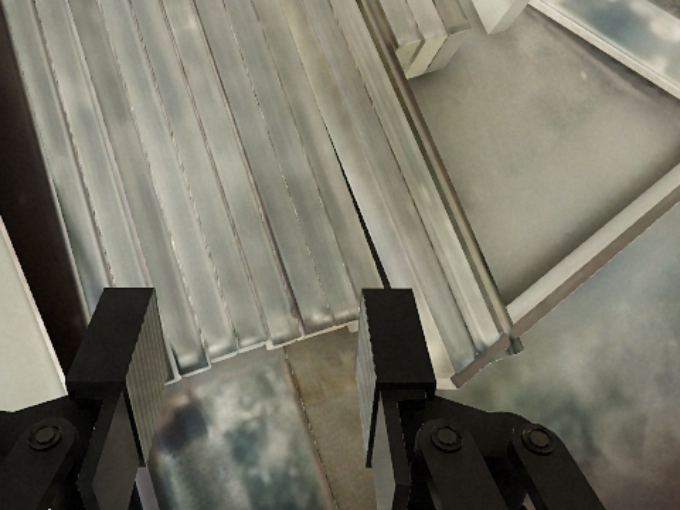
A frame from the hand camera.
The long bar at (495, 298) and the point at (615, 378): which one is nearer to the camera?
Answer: long bar at (495, 298)
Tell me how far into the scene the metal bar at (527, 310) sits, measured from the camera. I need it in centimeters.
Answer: 20.5
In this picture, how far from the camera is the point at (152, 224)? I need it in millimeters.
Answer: 186
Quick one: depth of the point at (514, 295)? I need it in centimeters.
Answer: 23.6
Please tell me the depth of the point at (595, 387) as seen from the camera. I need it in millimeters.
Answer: 235
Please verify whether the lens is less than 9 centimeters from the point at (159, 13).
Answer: Nope
